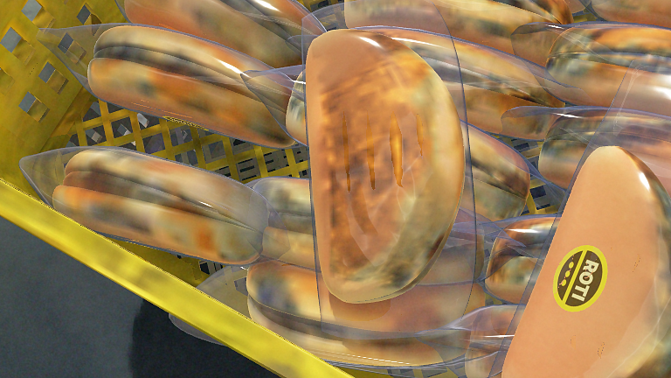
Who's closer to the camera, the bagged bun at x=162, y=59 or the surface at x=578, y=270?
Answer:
surface at x=578, y=270
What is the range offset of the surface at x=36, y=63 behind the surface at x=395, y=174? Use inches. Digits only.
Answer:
5.6
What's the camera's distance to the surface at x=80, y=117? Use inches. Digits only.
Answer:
25.7
